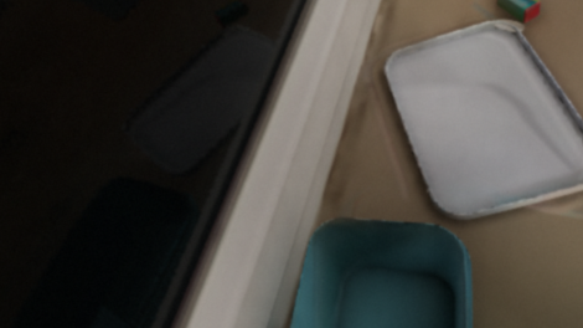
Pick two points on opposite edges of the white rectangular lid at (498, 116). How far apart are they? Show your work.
Real size ≈ 12.4 cm
Endpoints: (410, 148), (564, 94)
Apparent size = √((564 - 410)² + (148 - 94)²) = 163 px
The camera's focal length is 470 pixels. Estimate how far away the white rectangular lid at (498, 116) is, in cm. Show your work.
Distance = focal length · real size / apparent size = 470 · 12.4 / 163 = 35.8 cm
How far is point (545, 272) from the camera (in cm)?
29.8
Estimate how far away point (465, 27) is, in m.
0.443
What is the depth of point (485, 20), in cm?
44.1
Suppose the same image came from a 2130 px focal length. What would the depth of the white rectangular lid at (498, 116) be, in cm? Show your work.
Distance = focal length · real size / apparent size = 2130 · 12.4 / 163 = 162.0 cm
